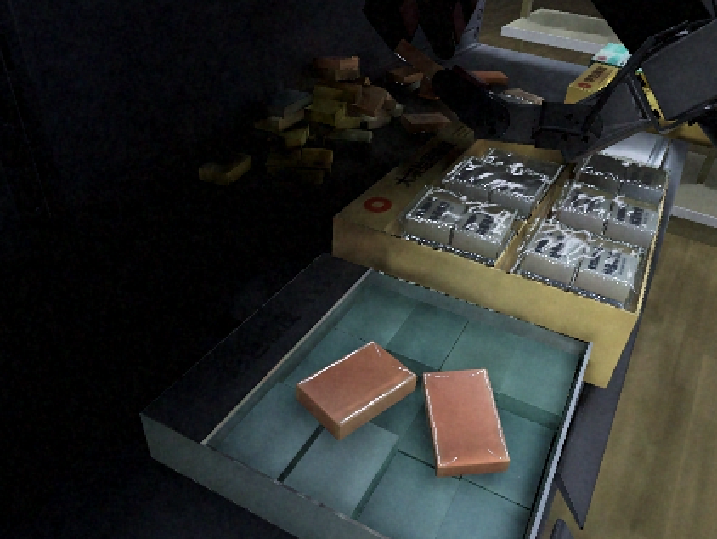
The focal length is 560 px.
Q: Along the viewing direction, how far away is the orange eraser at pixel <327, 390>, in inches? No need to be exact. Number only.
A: 9
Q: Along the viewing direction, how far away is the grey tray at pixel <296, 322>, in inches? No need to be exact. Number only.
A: 10
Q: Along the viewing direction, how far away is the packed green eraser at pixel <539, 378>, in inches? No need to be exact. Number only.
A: 10
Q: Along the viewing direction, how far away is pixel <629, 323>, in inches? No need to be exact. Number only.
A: 10
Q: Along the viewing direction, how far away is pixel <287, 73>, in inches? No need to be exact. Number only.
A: 19
